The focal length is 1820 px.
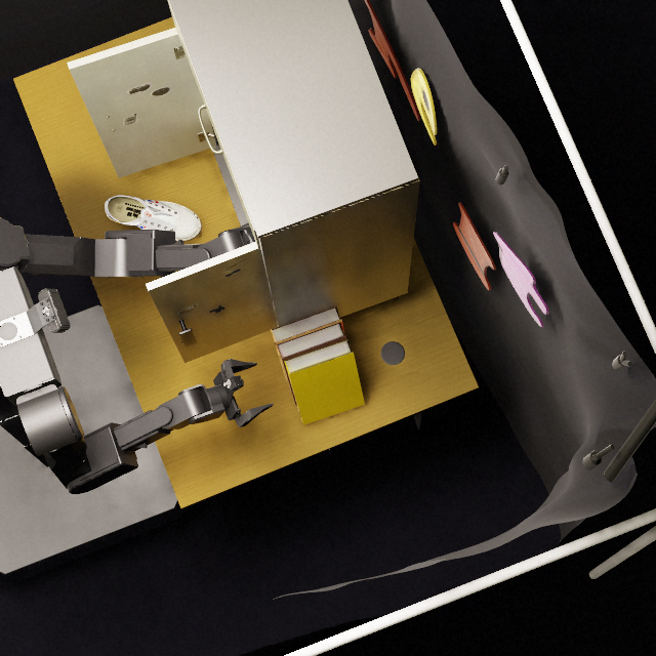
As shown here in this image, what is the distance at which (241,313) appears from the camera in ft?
13.34

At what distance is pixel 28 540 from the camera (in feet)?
16.00

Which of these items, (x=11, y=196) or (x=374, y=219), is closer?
(x=374, y=219)

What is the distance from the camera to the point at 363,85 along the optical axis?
3.48 m

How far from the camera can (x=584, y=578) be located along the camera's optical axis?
5065mm

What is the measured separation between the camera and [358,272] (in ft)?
13.08

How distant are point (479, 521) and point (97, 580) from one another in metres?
1.08

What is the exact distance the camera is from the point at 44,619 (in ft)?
16.63

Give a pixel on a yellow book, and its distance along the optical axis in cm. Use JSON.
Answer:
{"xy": [333, 385], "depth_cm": 429.6}

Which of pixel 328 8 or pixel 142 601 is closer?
pixel 328 8

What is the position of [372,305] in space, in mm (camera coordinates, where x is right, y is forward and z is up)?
(110, 4485, 54)

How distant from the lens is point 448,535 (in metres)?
5.10

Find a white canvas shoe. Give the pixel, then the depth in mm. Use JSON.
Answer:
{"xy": [128, 214], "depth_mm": 4532}

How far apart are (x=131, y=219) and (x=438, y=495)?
124.0 centimetres

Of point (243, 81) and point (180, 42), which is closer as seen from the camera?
point (243, 81)

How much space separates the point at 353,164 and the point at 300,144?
0.11 meters

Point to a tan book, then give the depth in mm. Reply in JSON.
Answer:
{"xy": [306, 328], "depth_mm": 4215}

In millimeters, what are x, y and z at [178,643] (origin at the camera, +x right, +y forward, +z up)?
(-413, 5048, -873)

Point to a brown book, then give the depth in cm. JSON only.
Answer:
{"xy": [334, 333], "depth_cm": 421.2}

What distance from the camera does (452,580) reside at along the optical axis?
199.64 inches

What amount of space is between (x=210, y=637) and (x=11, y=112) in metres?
1.65

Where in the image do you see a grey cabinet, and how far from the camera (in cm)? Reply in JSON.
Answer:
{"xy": [324, 180], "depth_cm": 344.0}
